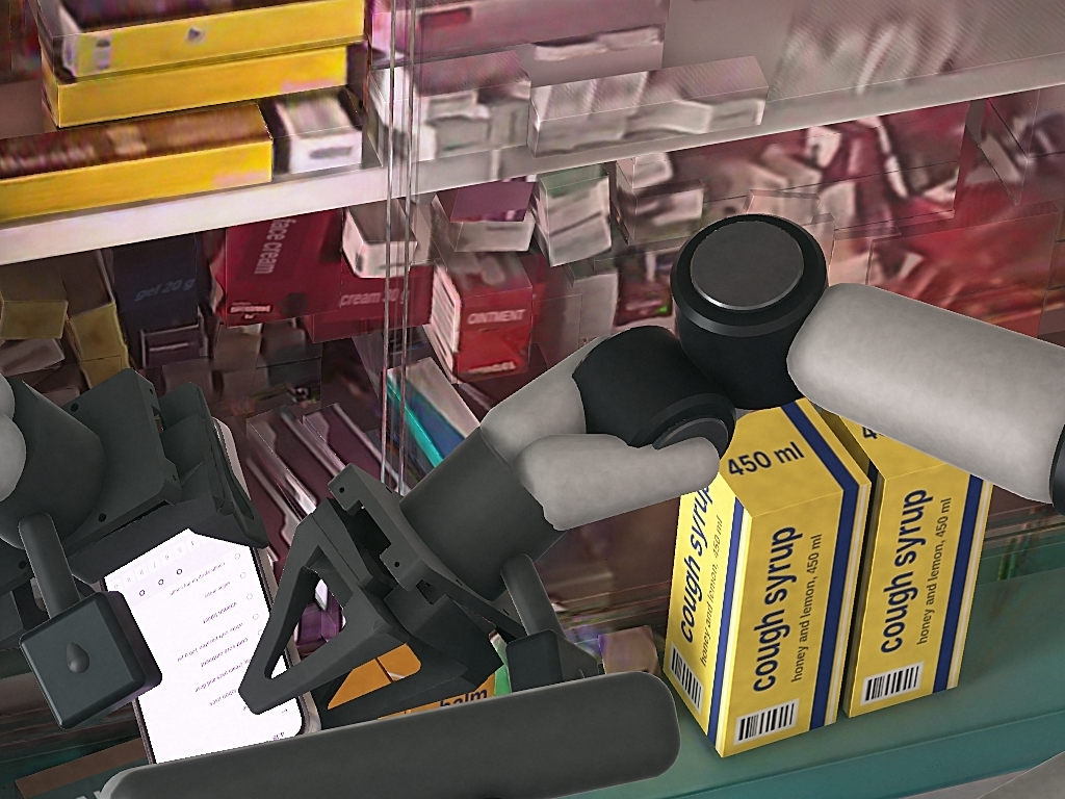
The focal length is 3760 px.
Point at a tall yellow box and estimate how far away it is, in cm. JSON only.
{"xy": [742, 586], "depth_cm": 186.4}
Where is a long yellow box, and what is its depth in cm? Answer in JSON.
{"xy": [245, 152], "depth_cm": 174.4}
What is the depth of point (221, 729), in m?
1.56
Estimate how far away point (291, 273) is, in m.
1.97
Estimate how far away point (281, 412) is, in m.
1.99
